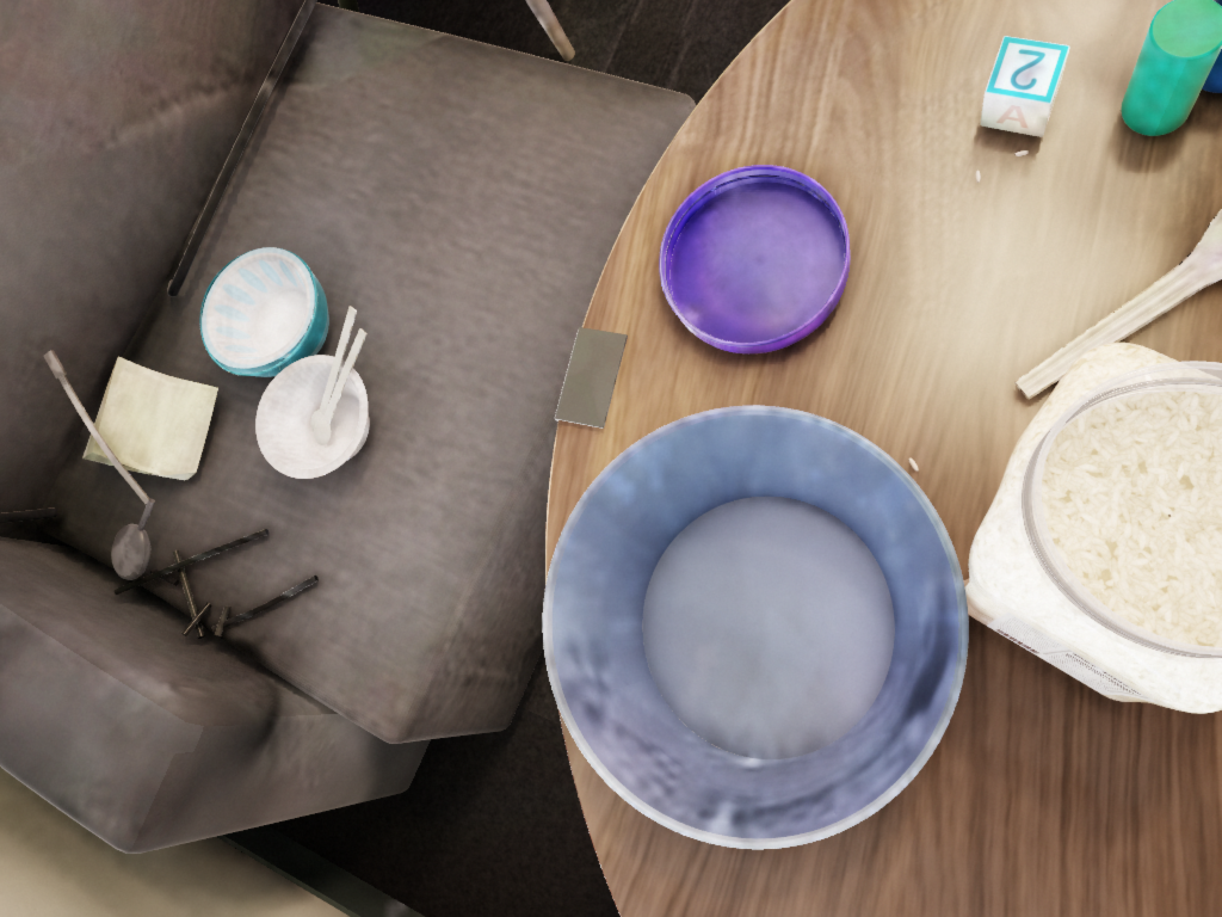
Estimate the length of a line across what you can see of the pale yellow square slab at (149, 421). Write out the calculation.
Physical size ≈ 13.9 cm
Edges: (100, 406), (205, 439)
Size in the image = √((205 - 100)² + (439 - 406)²) = 110 px
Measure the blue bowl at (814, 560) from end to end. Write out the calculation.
Physical size ≈ 17.9 cm
Edges: (755, 405), (755, 848)
Size in the image = 848 - 405 = 443 px
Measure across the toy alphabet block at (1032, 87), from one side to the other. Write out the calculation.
Physical size ≈ 3.0 cm
Edges: (990, 76), (1056, 94)
Size in the image = √((1056 - 990)² + (94 - 76)²) = 68 px
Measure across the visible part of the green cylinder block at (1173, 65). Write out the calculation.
Physical size ≈ 2.9 cm
Edges: (1139, 53), (1206, 77)
Size in the image = √((1206 - 1139)² + (77 - 53)²) = 71 px
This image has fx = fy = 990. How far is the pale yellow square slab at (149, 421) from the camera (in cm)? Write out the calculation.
Distance from the camera = focal length × physical size / size in the image = 990 × 13.9 / 110 = 125.1 cm
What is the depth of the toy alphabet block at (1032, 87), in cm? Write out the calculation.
Distance from the camera = focal length × physical size / size in the image = 990 × 3.0 / 68 = 43.7 cm
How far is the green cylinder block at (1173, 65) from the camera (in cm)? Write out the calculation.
Distance from the camera = focal length × physical size / size in the image = 990 × 2.9 / 71 = 40.4 cm
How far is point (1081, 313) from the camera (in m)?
0.453
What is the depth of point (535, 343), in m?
1.227
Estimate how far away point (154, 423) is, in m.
1.290
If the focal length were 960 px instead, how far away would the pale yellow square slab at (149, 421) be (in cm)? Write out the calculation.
Distance from the camera = focal length × physical size / size in the image = 960 × 13.9 / 110 = 121.3 cm
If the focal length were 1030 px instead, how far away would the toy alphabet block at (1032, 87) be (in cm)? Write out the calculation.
Distance from the camera = focal length × physical size / size in the image = 1030 × 3.0 / 68 = 45.4 cm
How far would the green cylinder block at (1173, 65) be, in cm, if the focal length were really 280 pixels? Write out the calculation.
Distance from the camera = focal length × physical size / size in the image = 280 × 2.9 / 71 = 11.4 cm
